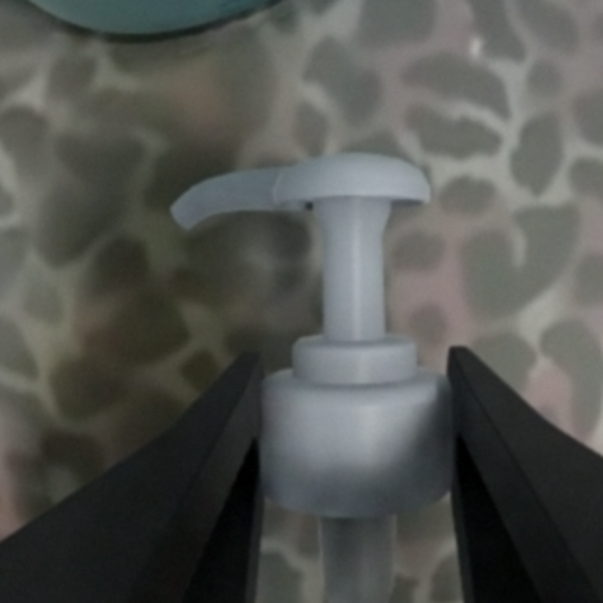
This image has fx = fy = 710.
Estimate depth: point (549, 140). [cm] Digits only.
16.3
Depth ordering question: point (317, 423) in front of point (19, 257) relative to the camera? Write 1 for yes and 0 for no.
1
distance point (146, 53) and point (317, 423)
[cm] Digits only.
11.7
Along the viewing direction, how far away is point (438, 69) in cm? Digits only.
16.6
